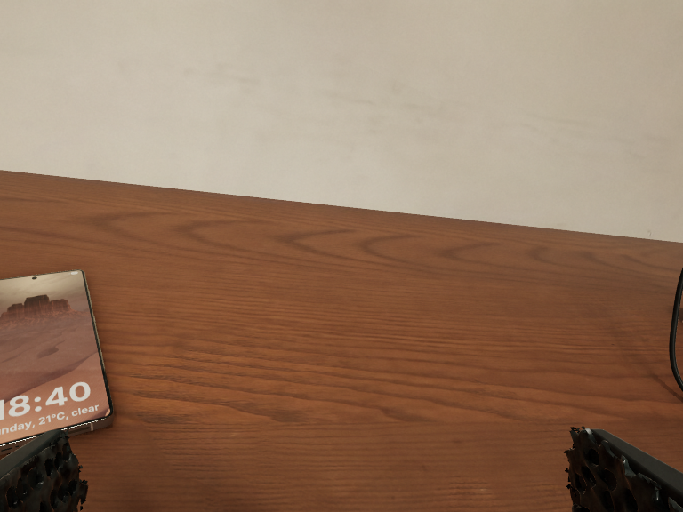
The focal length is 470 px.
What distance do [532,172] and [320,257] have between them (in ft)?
1.17

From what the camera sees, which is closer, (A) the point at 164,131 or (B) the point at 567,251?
(A) the point at 164,131

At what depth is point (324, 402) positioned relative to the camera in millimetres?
337

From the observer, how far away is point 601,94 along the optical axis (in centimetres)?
65.0

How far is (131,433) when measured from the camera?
0.907ft

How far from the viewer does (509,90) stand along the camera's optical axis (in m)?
0.61

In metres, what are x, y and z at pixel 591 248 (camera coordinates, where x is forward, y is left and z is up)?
(0.715, -0.356, 0.011)

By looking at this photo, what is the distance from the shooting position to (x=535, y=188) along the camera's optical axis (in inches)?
27.66

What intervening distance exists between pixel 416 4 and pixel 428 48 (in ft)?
0.16

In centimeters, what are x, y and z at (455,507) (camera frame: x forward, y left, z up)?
(29.3, -6.8, -15.2)

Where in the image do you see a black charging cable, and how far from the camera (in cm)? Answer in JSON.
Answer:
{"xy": [674, 326], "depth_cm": 44.7}

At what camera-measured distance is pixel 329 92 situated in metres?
0.56

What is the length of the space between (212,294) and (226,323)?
0.04 m

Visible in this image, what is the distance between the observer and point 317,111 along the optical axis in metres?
0.57

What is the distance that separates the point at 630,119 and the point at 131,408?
71.0 centimetres

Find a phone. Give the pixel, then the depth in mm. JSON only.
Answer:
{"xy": [45, 364], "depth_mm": 290}

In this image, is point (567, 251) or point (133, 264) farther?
point (567, 251)

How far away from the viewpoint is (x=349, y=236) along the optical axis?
0.57 m

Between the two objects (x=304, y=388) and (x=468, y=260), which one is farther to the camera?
(x=468, y=260)
